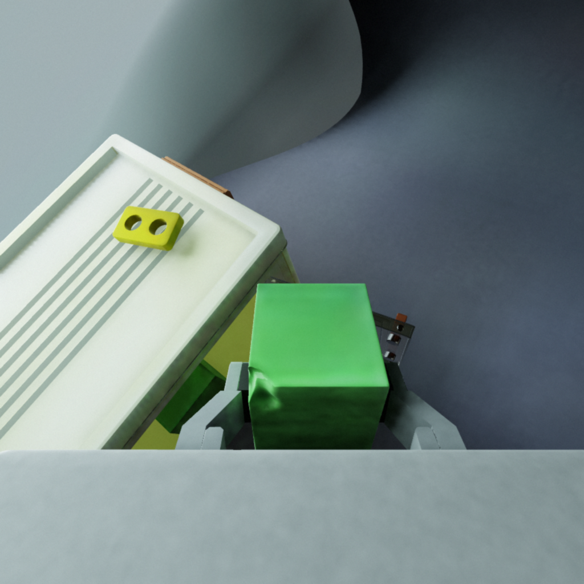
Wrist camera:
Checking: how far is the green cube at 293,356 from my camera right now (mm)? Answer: About 131 millimetres
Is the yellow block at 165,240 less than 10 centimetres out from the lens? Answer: No
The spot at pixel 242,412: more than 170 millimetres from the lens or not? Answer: No
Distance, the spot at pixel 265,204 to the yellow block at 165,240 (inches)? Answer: About 9.3 inches
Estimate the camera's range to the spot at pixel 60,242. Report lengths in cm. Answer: About 27.8 centimetres
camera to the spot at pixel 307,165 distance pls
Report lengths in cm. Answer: About 47.1 centimetres
